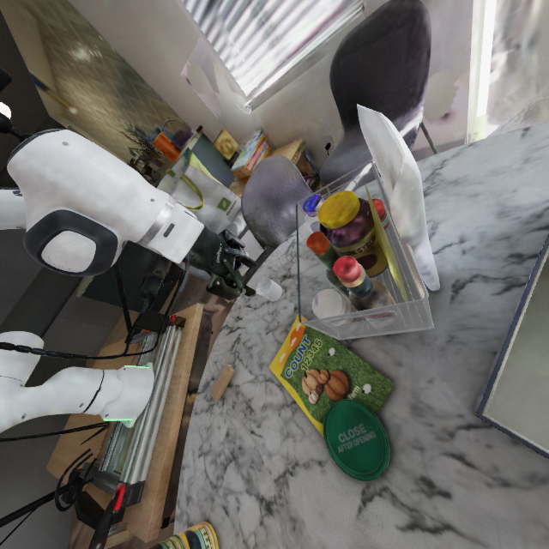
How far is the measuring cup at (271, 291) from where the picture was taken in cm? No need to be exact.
46 cm.
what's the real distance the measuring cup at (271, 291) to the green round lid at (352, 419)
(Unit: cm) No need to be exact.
27 cm.
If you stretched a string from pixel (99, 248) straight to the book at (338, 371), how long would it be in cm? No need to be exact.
39 cm.
